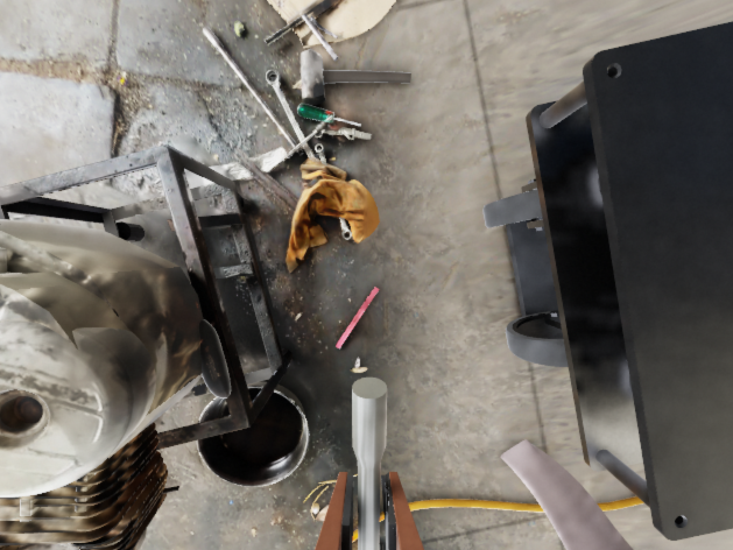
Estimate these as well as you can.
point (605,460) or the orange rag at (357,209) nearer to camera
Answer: Point (605,460).
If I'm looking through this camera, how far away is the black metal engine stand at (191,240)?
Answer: 38.9 cm.
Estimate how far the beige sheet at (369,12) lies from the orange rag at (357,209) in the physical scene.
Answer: 41.1 cm.
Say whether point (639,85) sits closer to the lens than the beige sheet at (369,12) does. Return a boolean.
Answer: True
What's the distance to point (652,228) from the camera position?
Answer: 25.9 cm.
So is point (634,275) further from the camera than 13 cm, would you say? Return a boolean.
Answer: True
